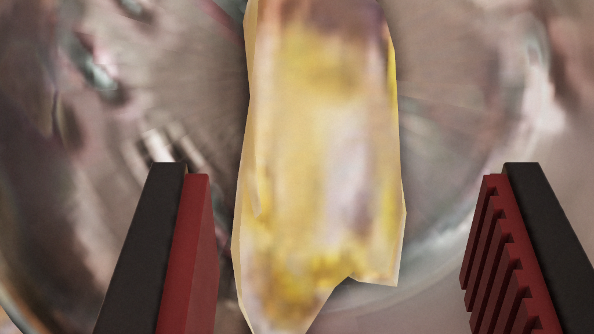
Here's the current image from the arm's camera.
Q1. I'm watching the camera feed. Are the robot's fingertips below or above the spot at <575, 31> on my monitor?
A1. below

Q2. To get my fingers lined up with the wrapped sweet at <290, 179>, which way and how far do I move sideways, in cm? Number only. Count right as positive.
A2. -0.8

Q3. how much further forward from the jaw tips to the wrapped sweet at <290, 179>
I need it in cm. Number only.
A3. 3.4

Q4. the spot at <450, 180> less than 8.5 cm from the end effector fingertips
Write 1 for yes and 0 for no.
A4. 1

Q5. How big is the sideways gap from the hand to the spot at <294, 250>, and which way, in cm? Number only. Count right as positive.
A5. -0.7

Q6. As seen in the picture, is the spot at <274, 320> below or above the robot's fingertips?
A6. below

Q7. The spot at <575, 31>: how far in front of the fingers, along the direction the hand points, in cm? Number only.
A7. 6.1

